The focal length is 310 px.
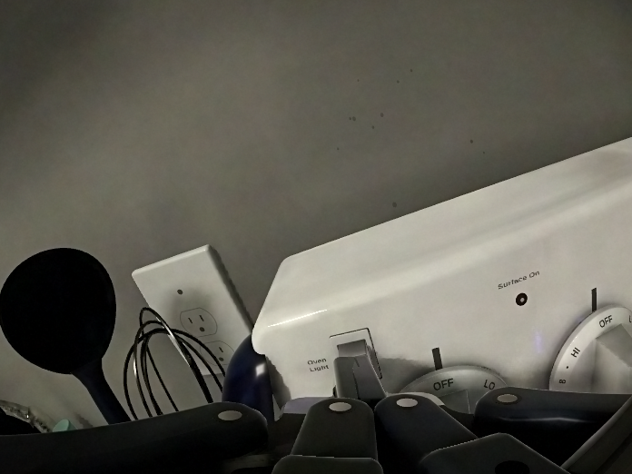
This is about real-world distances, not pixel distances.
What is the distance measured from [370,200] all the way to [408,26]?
0.115 m

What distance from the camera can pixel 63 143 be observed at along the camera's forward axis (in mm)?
197

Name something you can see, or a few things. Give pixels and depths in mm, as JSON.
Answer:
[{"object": "dark ladle", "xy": [44, 305], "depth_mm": 158}, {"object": "wire whisk", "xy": [144, 348], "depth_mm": 128}]

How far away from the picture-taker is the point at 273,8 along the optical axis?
6.10 inches

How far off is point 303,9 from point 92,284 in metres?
0.227

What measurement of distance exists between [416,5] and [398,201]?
129 millimetres

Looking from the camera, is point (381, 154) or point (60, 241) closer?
point (381, 154)

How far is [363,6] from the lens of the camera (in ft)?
0.496

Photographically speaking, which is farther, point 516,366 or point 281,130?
point 281,130

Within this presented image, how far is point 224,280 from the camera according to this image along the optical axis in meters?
0.227

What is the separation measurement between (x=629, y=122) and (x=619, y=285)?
18.5 cm

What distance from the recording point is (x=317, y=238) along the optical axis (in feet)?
0.699

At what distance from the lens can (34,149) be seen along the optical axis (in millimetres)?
200

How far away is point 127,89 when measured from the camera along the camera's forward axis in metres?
0.179

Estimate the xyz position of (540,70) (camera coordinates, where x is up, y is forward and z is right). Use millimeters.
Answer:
(113, 152, 152)

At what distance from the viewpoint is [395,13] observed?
151 mm

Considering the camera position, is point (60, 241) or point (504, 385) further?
point (60, 241)

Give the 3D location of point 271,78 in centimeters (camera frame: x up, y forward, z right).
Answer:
(9.7, 17.4, -2.7)
